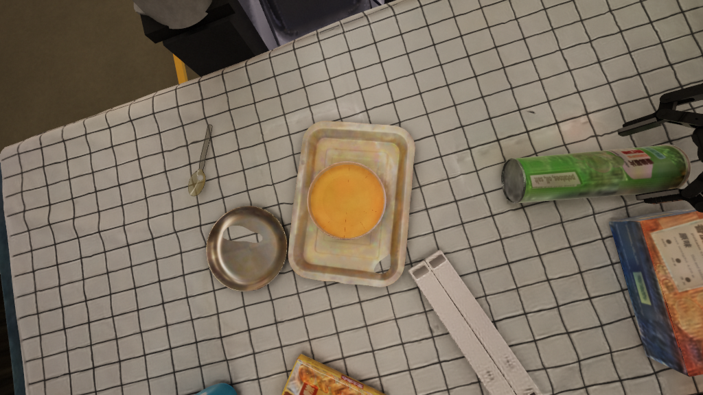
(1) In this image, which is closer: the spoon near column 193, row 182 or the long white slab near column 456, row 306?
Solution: the long white slab
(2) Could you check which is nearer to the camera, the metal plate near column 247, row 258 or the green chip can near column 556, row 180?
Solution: the green chip can
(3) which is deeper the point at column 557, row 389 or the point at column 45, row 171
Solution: the point at column 45, row 171
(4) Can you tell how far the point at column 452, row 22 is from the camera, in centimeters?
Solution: 47.1 cm
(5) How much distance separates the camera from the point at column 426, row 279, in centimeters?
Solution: 41.3 cm
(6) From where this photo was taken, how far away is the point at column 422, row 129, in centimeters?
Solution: 45.6 cm
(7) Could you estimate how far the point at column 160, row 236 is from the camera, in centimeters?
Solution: 48.5 cm
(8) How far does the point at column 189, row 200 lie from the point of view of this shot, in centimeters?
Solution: 48.7 cm
